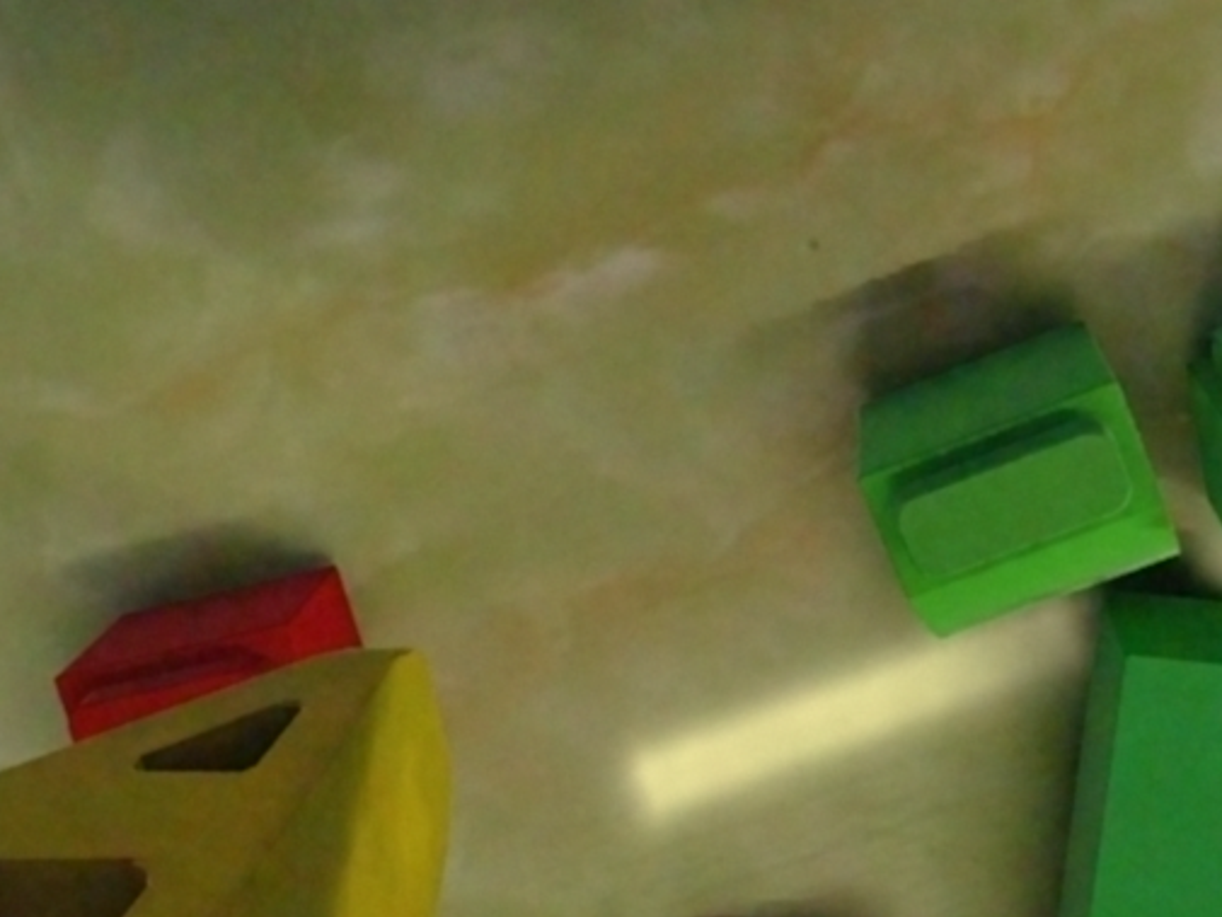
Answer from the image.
Question: Is the green toy brick @ (947, 477) more than 2 centimetres in width? True or false?
Answer: true

